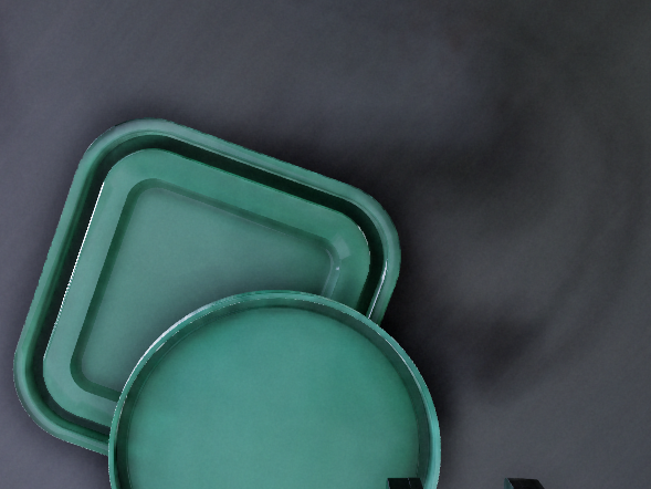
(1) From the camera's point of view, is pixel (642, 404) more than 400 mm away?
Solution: No
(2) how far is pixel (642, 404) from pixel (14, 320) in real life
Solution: About 174 mm
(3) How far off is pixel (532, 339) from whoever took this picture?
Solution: About 208 mm
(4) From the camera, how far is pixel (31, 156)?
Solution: About 202 mm
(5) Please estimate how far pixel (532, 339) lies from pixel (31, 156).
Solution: About 145 mm
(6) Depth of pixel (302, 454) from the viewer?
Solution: About 200 mm
